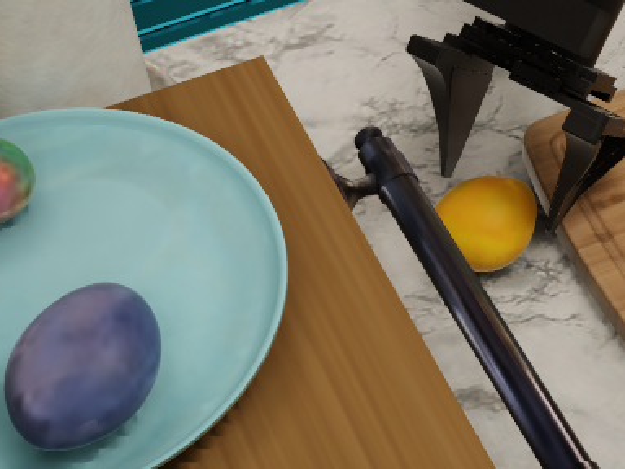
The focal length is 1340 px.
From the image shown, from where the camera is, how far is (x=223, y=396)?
62.4 centimetres

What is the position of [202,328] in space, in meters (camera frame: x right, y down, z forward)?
(-0.054, 0.046, 0.664)

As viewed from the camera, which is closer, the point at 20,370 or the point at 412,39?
the point at 20,370

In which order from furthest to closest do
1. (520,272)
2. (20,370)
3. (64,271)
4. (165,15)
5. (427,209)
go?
(165,15) > (520,272) > (427,209) > (64,271) > (20,370)

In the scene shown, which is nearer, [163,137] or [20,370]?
[20,370]

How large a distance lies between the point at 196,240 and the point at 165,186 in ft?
0.140

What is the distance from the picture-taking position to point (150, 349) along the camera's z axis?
616mm

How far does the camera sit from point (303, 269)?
2.258 ft

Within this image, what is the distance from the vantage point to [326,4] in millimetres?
1005

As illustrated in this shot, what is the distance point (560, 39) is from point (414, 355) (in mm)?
174

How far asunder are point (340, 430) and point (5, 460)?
155 mm

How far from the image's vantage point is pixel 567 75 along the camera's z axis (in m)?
0.723

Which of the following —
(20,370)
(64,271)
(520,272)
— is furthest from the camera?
(520,272)

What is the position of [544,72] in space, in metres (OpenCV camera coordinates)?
(0.126, -0.088, 0.726)

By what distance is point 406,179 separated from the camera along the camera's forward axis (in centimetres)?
76.1

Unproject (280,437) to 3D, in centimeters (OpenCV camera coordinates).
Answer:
(-1.5, 9.4, 62.4)

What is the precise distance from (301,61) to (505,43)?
26.3 centimetres

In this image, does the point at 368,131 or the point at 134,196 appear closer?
the point at 134,196

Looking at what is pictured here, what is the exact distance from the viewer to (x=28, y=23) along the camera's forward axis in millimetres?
755

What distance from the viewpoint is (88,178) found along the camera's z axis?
0.737 m

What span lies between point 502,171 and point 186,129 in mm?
245

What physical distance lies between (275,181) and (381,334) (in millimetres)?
119

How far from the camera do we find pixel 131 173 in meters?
0.735
